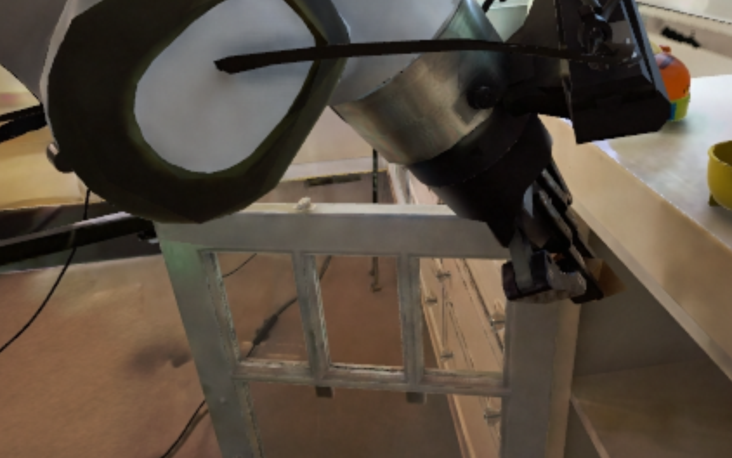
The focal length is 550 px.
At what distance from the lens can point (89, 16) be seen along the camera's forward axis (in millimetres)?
179

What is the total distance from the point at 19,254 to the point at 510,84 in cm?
65.5

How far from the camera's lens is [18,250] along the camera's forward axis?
0.685m

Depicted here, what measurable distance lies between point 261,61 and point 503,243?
178mm

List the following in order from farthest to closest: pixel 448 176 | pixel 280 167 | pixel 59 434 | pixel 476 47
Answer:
pixel 59 434 > pixel 448 176 > pixel 280 167 > pixel 476 47

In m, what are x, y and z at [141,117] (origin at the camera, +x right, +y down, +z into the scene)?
(-0.072, -0.036, 0.180)

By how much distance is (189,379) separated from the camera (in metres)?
1.820

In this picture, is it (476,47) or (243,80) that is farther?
(243,80)

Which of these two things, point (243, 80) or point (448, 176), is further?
point (448, 176)

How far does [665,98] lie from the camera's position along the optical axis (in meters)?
0.202

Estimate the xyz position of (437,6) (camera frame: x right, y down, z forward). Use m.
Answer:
(0.031, -0.095, 0.230)

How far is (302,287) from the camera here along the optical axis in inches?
27.07

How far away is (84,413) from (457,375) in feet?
4.778

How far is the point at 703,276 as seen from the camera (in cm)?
32.9

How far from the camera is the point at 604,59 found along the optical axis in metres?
0.163

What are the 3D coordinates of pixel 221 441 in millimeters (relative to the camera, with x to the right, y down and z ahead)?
(-218, 322, 863)

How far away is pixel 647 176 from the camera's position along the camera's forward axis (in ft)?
1.298

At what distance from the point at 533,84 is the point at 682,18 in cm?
99.5

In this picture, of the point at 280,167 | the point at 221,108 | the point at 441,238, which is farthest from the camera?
the point at 441,238

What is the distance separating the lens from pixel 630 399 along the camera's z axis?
70.3cm

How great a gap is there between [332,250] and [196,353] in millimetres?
272

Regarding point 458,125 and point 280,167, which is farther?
point 458,125

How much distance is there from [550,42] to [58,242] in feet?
2.133
